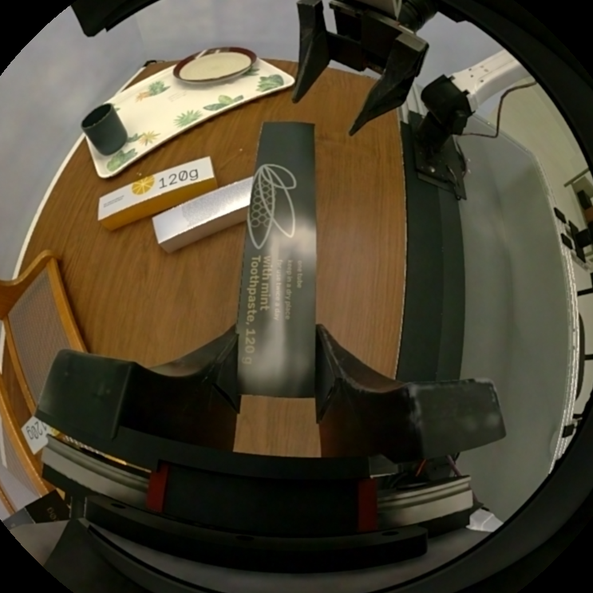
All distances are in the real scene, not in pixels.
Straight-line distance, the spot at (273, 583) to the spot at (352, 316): 31.9 cm.
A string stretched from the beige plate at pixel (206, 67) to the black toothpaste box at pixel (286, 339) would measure 69.0 cm.
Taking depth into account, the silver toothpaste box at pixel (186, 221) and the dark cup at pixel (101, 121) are 27.5 cm apart.
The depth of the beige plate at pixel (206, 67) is 41.7 cm.
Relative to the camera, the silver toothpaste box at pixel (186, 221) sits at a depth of 29.3 cm.
